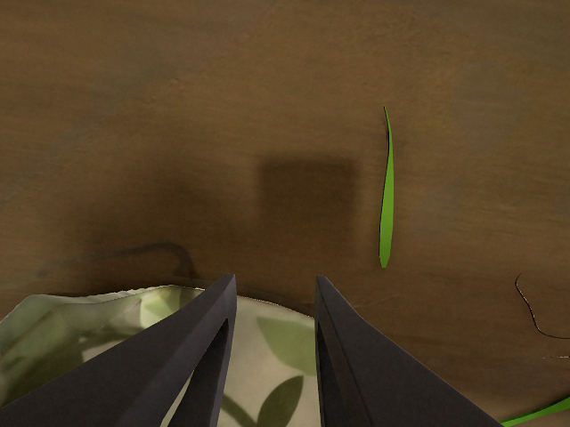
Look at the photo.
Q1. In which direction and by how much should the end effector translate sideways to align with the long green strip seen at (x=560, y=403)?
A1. 18.2 cm to the right

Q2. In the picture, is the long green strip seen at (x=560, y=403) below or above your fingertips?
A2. Below

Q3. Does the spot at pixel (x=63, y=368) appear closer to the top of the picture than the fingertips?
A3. No

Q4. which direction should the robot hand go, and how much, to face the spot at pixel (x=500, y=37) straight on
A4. 8.3 cm to the right and 7.6 cm up

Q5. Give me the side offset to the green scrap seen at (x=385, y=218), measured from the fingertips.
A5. 4.9 cm to the right

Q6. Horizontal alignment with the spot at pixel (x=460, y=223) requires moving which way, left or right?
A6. Right

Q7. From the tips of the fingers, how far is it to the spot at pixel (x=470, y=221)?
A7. Around 10.7 cm

